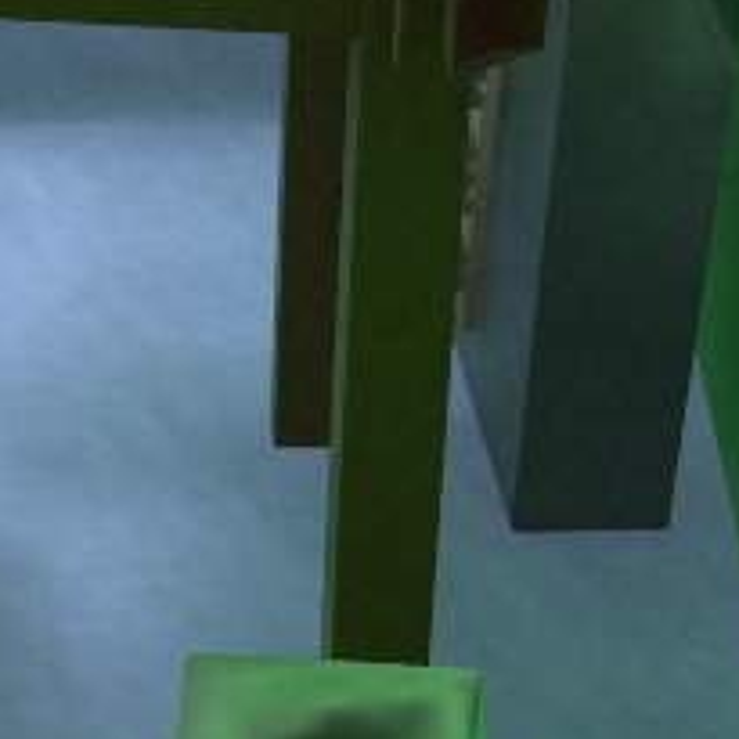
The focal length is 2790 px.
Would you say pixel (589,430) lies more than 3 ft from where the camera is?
Yes.
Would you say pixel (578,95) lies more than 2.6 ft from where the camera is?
Yes.
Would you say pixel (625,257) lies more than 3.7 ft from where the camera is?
Yes.
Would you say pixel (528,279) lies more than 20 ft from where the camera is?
No.
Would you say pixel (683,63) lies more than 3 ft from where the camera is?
Yes.
